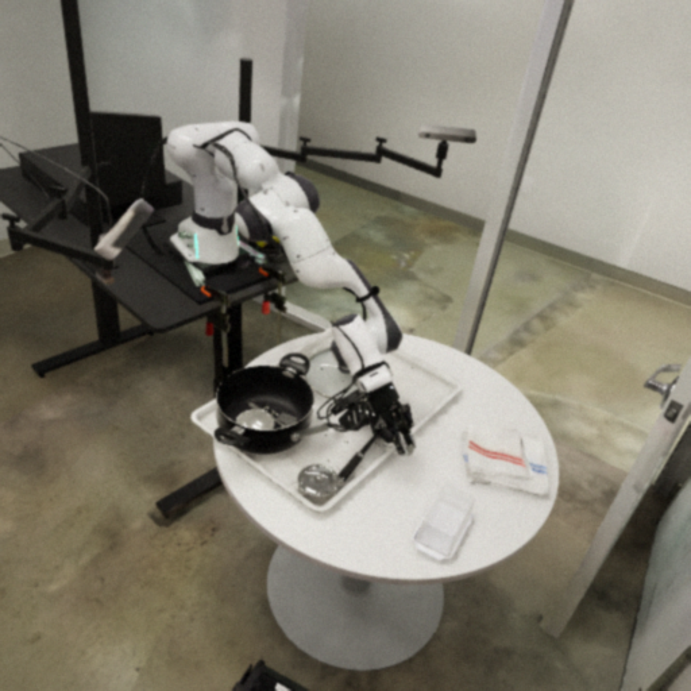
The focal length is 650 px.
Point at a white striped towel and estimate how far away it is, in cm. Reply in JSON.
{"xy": [540, 466], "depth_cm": 166.1}
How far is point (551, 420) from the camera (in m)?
2.95
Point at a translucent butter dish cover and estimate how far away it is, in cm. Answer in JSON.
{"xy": [436, 521], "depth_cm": 141.4}
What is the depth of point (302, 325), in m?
3.32
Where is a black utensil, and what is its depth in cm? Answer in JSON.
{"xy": [344, 475], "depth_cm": 156.3}
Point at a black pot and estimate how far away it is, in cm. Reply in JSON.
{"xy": [249, 382], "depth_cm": 174.2}
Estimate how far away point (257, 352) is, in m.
3.10
